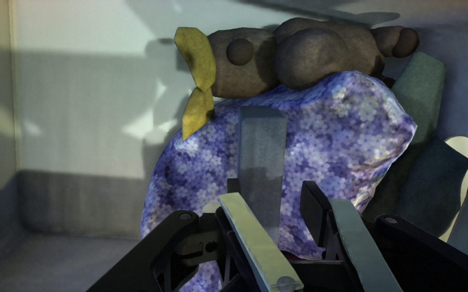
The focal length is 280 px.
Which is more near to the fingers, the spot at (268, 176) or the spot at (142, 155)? spot at (268, 176)
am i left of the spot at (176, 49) No.
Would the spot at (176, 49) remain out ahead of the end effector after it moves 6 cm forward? Yes.
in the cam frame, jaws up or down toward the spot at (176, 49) up
